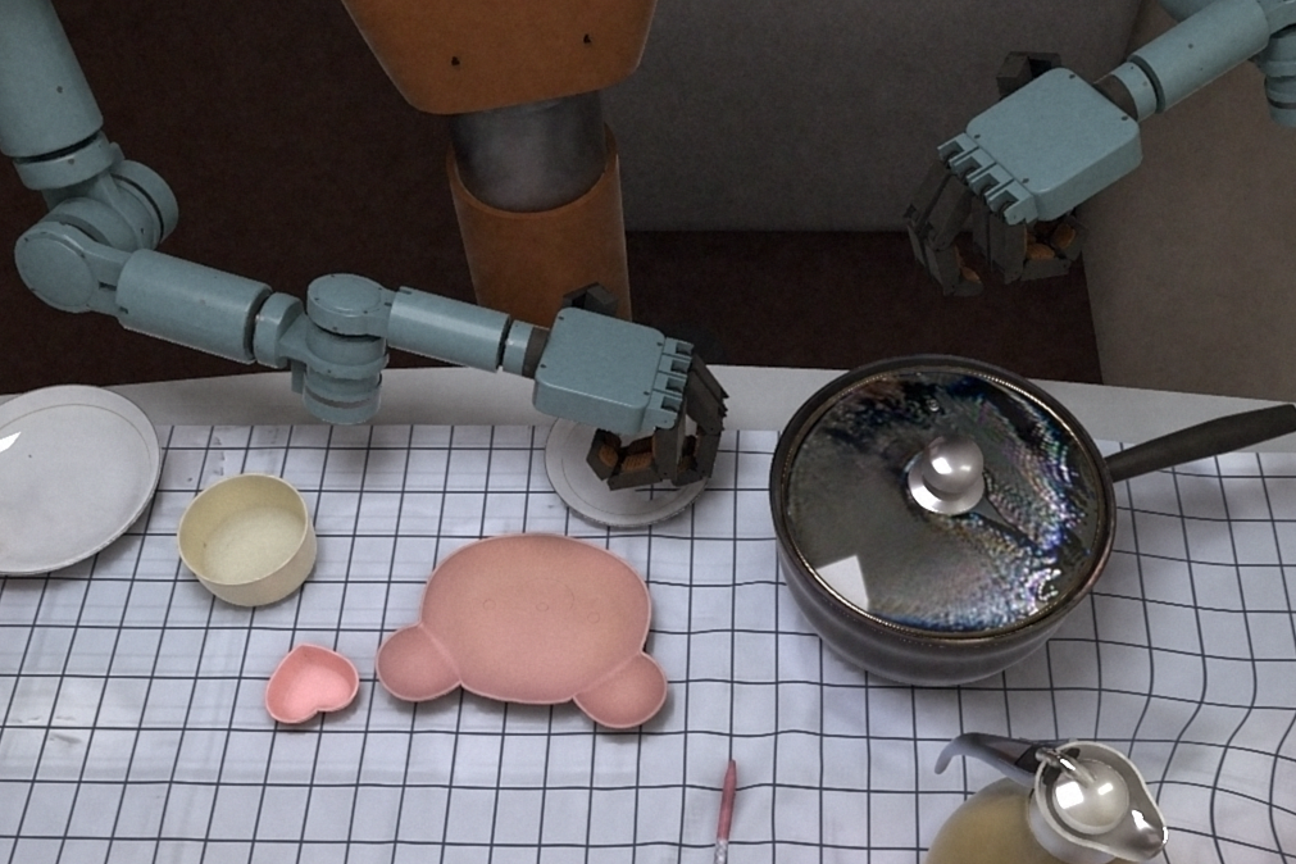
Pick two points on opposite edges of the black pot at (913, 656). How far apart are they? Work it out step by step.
Physical span ≈ 23.2 cm
Edges: (1004, 669), (1043, 389)
Span in the image = √((1043 − 1004)² + (669 − 389)²) = 283 px
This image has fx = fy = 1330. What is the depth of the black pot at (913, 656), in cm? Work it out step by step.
Distance from the camera = focal length × physical span ÷ span in the image = 1330 × 23.2 ÷ 283 = 109.0 cm
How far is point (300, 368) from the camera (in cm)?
109.4
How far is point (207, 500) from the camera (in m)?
1.139
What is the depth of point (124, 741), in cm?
108.2
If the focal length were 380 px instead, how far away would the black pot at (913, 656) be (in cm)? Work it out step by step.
Distance from the camera = focal length × physical span ÷ span in the image = 380 × 23.2 ÷ 283 = 31.2 cm
